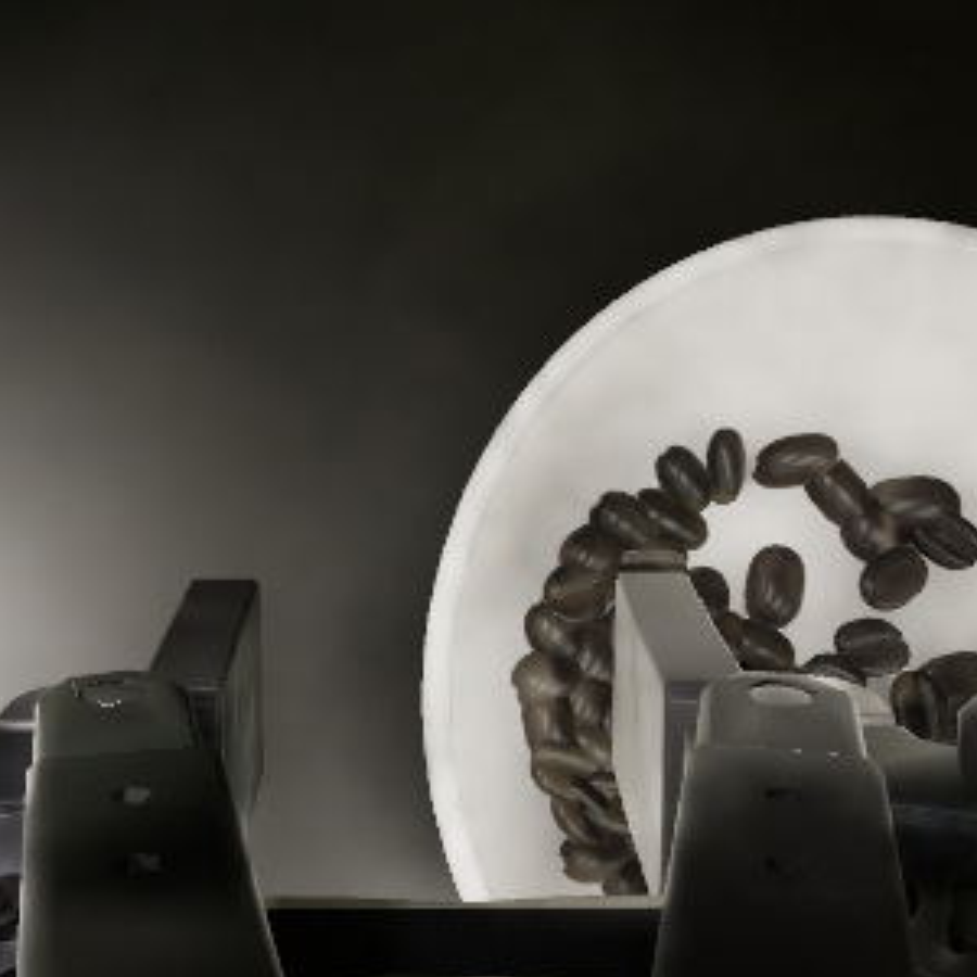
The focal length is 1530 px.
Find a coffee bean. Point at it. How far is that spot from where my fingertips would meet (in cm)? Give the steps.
Where the fingertips would meet: at (438, 669), depth ≈ 16.4 cm
Coffee bean: at (766, 591), depth ≈ 22.0 cm
Forward = object depth - fingertip depth = 22.0 - 16.4 = 5.6 cm
Right of the fingertips ≈ 4.8 cm
Down from the fingertips ≈ -0.3 cm
Straight-line distance = √(forward² + right² + down²) = √(5.6² + 4.8² + (-0.3)²) = 7.4 cm
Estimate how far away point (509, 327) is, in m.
0.232
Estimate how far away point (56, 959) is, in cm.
6.9
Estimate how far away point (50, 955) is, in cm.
6.9
